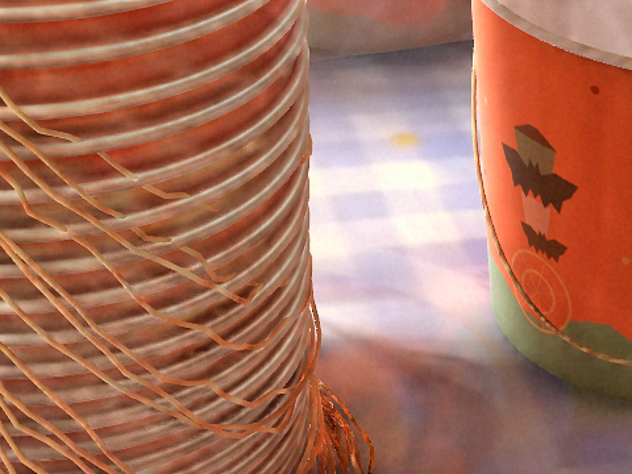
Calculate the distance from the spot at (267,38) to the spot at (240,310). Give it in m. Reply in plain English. Between the spot at (267,38) and the spot at (240,310), the distance is 0.077 m.
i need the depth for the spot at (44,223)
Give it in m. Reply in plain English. Along the camera's viewing axis, the spot at (44,223) is 0.570 m out.
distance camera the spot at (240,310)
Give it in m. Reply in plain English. In camera coordinates, the spot at (240,310) has a depth of 0.615 m.
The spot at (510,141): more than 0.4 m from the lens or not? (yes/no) Yes
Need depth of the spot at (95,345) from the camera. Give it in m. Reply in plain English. In camera coordinates, the spot at (95,345) has a depth of 0.593 m.
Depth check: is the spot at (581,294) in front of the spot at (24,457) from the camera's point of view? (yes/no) No
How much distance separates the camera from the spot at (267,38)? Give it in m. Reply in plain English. The distance from the camera to the spot at (267,38) comes out to 0.588 m.
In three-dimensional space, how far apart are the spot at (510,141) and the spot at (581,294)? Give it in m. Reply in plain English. The segment joining the spot at (510,141) and the spot at (581,294) has a length of 0.055 m.
